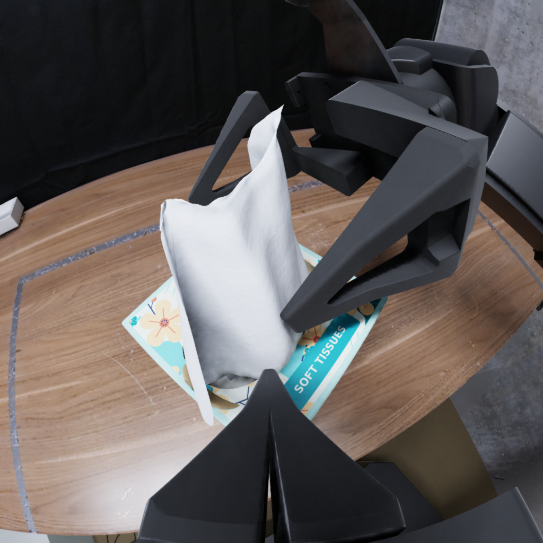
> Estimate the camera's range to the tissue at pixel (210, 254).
Approximately 0.078 meters.
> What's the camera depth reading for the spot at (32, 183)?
Depth: 0.501 meters.
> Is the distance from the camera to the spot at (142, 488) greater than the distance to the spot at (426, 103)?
yes
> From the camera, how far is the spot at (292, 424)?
Its depth is about 0.061 meters.
